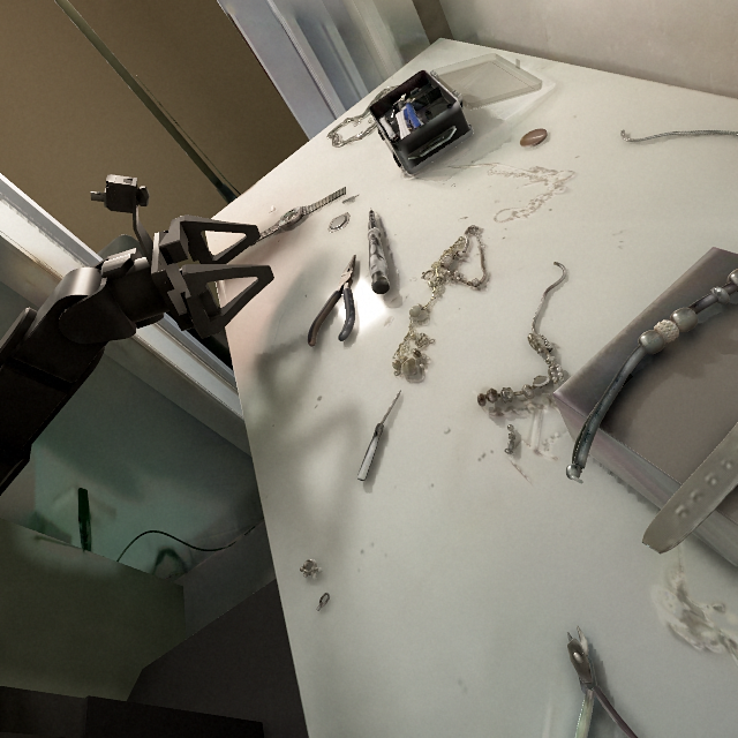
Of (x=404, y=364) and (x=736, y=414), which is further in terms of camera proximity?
(x=404, y=364)

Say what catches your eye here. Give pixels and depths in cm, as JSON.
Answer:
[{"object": "nippers", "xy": [581, 654], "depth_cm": 24.1}, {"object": "beaded charm bracelet", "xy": [649, 340], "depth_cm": 24.9}, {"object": "blue handled needle nose pliers", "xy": [324, 313], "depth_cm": 51.9}]

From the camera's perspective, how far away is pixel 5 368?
1.555 ft

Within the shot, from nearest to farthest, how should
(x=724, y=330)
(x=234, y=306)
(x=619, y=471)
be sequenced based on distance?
(x=724, y=330)
(x=619, y=471)
(x=234, y=306)

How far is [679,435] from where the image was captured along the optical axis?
0.227 metres

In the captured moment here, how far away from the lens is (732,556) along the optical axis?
22.7 centimetres

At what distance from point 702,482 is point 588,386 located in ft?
0.233

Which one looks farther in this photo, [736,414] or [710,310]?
[710,310]

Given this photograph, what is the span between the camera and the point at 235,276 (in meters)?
0.453

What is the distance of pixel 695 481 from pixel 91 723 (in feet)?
2.441

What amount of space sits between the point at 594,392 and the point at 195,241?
43.7cm

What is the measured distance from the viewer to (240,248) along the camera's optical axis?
552mm

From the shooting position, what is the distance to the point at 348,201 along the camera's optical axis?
0.653 m

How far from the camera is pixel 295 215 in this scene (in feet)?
2.279

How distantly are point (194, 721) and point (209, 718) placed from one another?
1.31 inches

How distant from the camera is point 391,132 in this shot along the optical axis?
2.034ft

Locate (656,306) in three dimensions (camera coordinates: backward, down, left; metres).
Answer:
(-0.272, -0.034, -0.157)

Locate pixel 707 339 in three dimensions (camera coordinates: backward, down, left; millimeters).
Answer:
(-247, -15, -168)
